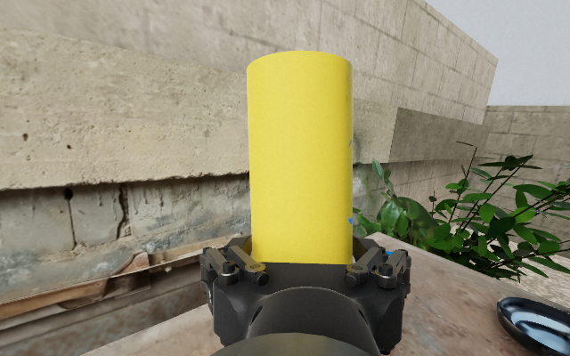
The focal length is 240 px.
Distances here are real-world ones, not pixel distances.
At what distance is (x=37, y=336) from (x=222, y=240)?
437 mm

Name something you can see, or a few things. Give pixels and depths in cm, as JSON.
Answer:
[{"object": "yellow cylinder", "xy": [296, 93], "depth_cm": 16.4}]

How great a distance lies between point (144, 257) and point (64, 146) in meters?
0.310

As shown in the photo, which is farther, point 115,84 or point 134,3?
point 134,3

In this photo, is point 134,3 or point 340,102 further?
point 134,3

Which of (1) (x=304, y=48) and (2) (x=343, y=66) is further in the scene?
(1) (x=304, y=48)

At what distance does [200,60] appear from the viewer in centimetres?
70.0

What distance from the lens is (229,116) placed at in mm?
722

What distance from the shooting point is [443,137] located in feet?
5.735

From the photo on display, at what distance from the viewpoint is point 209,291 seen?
5.80 inches

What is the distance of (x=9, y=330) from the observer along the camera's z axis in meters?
0.483

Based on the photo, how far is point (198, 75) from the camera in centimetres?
64.3

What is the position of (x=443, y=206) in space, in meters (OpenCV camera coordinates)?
(0.849, 0.155, 1.288)

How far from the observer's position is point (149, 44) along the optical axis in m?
0.617

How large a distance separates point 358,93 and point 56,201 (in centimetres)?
117.2

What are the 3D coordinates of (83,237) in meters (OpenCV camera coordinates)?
(-0.525, 0.154, 0.628)

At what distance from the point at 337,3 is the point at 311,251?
110.4 cm

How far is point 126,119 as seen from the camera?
0.569 metres
